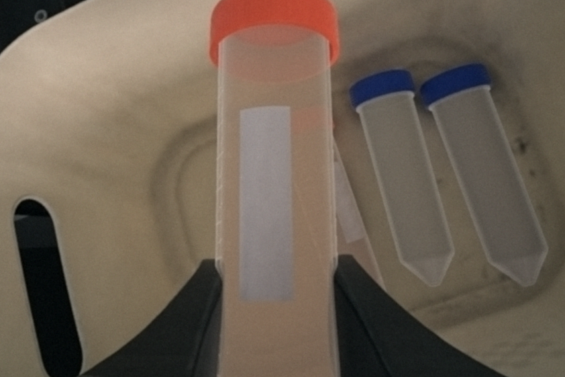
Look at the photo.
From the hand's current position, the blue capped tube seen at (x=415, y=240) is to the right.
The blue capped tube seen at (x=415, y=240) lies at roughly 0.24 meters from the camera.
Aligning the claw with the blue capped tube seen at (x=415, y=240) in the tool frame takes 0.07 meters to the right and 0.05 meters down.
